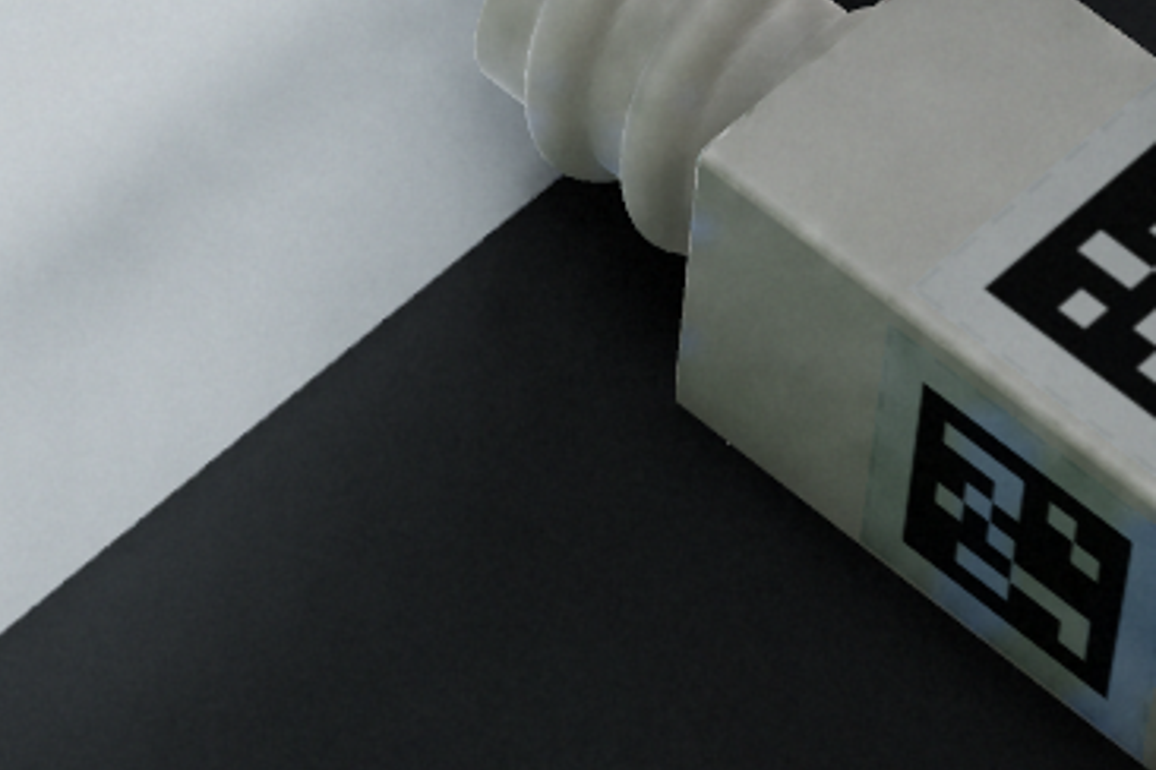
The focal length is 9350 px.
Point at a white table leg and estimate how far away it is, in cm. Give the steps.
Location: (974, 437)
Opposite edges: (754, 460), (1099, 19)
Size in the image = √((1099 - 754)² + (460 - 19)²) = 560 px
True size ≈ 4.1 cm
Distance = focal length · true size / size in the image = 9350 · 4.1 / 560 = 68.5 cm
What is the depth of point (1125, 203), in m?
0.657
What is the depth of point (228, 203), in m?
0.694
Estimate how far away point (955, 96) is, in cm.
66.3
